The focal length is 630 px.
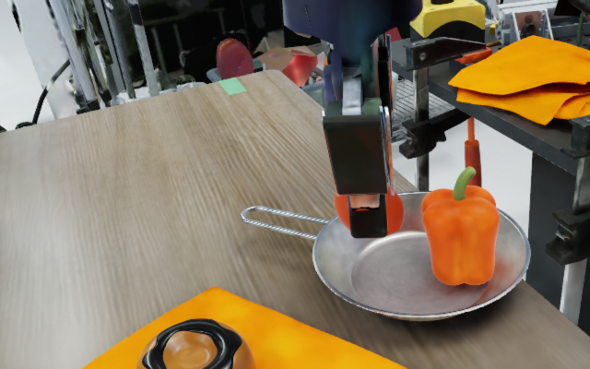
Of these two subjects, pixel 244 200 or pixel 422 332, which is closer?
pixel 422 332

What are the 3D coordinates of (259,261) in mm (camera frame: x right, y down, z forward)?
(-26, 56, 454)

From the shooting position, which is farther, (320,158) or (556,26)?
(556,26)

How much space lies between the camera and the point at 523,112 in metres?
0.59

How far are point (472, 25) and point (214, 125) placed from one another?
34.4 cm

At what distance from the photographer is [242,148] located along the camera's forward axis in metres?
0.63

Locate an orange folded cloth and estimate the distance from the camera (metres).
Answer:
(549, 90), 0.596 metres

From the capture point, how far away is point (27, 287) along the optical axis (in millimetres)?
463

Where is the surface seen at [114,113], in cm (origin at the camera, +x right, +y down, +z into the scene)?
(-21.9, -8.7, 76.3)

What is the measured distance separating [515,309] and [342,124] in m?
0.17

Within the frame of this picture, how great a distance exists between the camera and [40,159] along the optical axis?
0.67 meters

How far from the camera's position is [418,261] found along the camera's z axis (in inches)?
16.83

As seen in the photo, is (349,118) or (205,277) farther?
(205,277)

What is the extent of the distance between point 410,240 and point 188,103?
399mm

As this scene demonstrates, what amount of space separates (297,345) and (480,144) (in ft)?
6.15

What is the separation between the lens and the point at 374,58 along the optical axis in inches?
12.64

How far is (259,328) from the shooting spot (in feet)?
1.21

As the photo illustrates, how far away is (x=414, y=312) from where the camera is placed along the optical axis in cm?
38.5

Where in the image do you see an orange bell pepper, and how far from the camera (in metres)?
(445, 222), 0.370 metres

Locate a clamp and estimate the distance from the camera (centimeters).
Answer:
(425, 137), 73.6 centimeters
